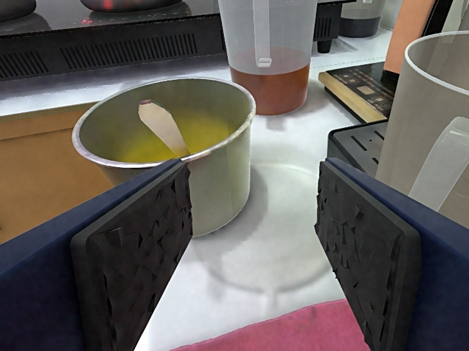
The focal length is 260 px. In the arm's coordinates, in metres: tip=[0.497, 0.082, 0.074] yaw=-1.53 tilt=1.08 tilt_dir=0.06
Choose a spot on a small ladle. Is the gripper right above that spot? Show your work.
Small ladle: pixel (150, 110)
Spot straight below the gripper: (267, 334)
Offset right in the picture ≈ -0.044 m
Offset up in the picture ≈ 0.045 m
Picture right, in the arm's axes = (cos(yaw), sin(yaw)) = (cos(-1.53), sin(-1.53)) = (0.041, -0.999)
Picture up, in the arm's axes = (-sin(yaw), cos(yaw)) = (0.999, 0.041)
Move = offset right × picture right + offset up × picture up = -0.044 × (0.041, -0.999) + 0.045 × (0.999, 0.041) = (0.043, 0.046) m
Goal = tip + move = (0.497, 0.082) + (0.043, 0.046) = (0.540, 0.128) m
Distance to move = √(0.043² + 0.046²) = 0.063 m
Lined up (within 0.02 m)? 0.063 ≥ 0.02, so no
